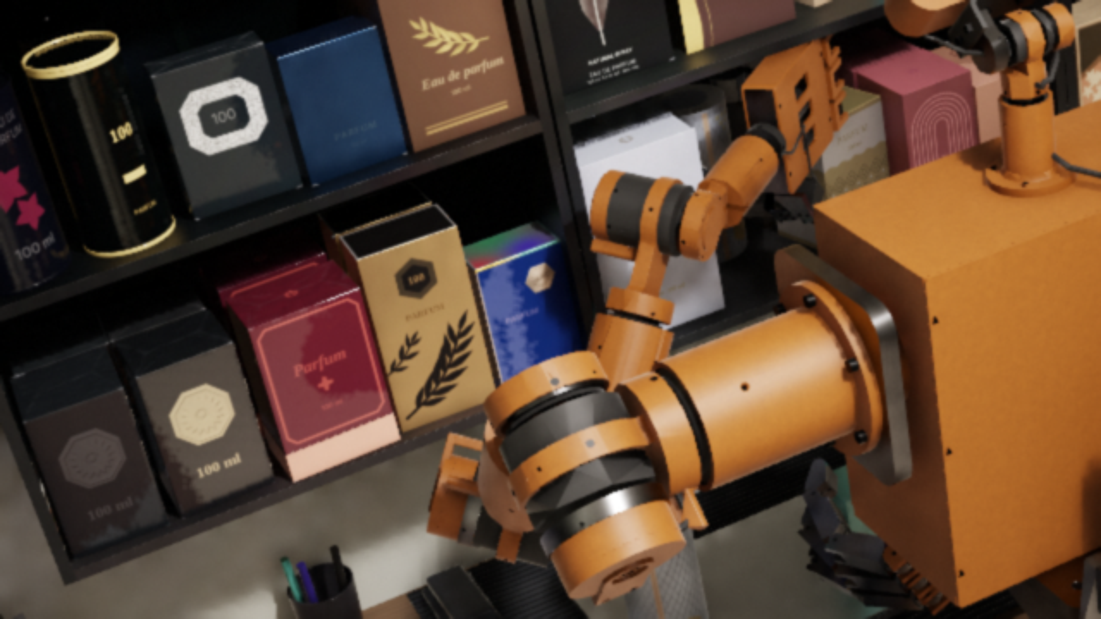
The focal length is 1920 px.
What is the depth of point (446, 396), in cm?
187.9
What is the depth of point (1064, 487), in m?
1.486
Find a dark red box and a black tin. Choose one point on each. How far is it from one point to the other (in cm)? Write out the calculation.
Dark red box: at (367, 434), depth ≈ 184.8 cm
Black tin: at (92, 124), depth ≈ 163.8 cm
Gap across the image ≈ 35.1 cm
Depth gap = 184.8 − 163.8 = 21.0 cm
Total distance = √(gap across the image² + depth gap²) = √(35.1² + 21.0²) = 40.9 cm
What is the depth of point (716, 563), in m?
2.148
